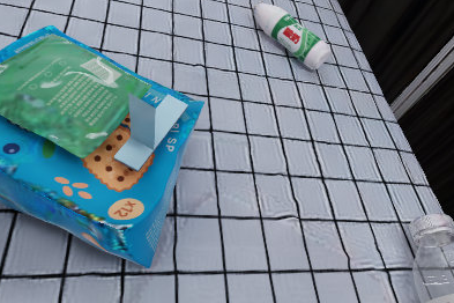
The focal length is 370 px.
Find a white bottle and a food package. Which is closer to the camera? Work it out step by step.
White bottle: at (315, 46), depth: about 45.9 cm
Food package: at (72, 117), depth: about 25.9 cm
Comparison: 25.9 < 45.9
Closer: food package
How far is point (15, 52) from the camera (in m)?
0.29
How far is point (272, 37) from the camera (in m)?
0.49
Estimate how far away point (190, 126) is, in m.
0.30
